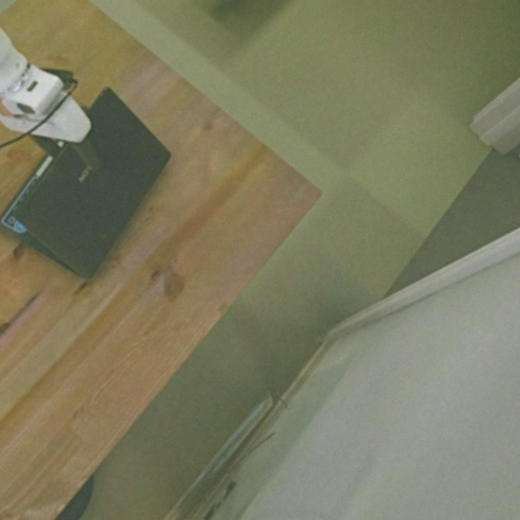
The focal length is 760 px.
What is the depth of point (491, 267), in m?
1.267
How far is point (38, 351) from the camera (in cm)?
133.2
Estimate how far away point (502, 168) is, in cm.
243.3
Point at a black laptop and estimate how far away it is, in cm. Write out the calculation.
Position in the image: (84, 203)
Edge pixels: (41, 253), (134, 113)
Apparent span = sqrt((134 - 41)^2 + (253 - 113)^2) = 168 px
Physical span: about 30.6 cm
Distance = focal length * physical span / apparent span = 760 * 30.6 / 168 = 138.4 cm
